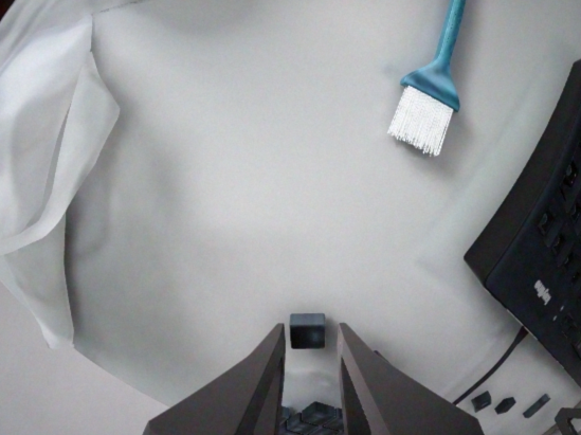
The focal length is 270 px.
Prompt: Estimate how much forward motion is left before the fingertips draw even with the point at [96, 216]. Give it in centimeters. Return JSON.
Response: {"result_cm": 0.8}

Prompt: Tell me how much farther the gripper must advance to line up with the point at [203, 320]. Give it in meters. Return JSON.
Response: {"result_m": 0.009}

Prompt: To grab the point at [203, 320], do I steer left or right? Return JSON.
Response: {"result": "left"}

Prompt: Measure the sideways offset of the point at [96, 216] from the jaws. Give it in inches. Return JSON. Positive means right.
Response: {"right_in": -4.1}

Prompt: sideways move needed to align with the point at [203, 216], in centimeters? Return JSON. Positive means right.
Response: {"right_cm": -4.4}

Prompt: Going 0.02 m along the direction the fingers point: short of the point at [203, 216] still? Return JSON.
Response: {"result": false}

